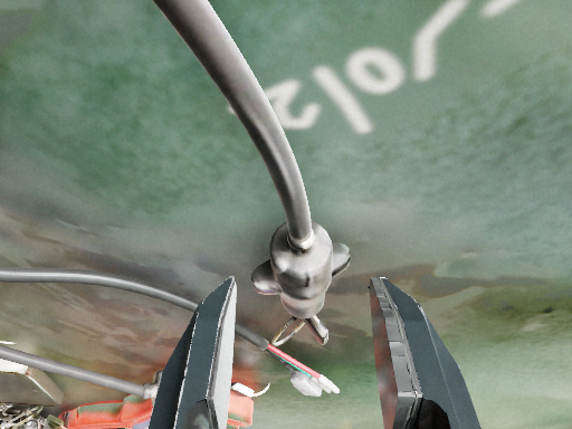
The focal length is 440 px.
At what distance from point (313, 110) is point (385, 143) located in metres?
0.027

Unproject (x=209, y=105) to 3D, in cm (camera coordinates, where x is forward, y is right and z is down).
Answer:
(13.5, -2.4, -3.4)

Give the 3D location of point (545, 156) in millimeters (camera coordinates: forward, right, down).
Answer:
(144, 86, -19)

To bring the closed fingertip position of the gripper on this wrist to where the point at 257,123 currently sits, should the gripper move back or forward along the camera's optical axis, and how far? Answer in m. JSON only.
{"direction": "back", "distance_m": 0.056}

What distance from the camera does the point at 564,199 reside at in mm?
159

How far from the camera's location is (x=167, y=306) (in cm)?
23.7

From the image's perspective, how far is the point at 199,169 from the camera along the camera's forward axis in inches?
6.14

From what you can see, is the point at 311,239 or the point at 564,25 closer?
the point at 564,25

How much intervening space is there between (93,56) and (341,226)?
10.6 cm

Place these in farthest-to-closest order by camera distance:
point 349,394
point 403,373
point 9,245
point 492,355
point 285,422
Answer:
point 285,422 > point 349,394 > point 492,355 > point 9,245 > point 403,373

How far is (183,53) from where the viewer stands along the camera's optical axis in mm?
122

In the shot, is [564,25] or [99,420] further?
[99,420]

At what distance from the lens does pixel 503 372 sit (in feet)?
0.941

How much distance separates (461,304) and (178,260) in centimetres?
14.2

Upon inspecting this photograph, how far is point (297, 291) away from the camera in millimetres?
166

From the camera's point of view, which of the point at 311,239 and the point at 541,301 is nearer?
the point at 311,239

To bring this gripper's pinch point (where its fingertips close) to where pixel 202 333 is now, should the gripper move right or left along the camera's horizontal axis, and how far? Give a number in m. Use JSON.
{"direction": "left", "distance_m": 0.029}

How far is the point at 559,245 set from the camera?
180 mm

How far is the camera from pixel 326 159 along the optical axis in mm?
150

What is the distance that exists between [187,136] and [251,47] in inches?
1.57

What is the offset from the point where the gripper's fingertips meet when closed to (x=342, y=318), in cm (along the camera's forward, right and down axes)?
(8.6, 2.4, 3.4)

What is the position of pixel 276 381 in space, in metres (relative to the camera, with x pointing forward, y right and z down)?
(0.319, -0.007, 0.122)

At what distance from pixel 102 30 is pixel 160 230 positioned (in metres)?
0.088

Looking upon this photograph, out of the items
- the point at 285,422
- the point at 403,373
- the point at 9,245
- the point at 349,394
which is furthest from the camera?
the point at 285,422

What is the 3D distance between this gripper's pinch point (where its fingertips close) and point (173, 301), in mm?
92

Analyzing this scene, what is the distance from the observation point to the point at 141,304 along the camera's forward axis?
0.236m

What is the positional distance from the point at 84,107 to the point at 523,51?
5.07 inches
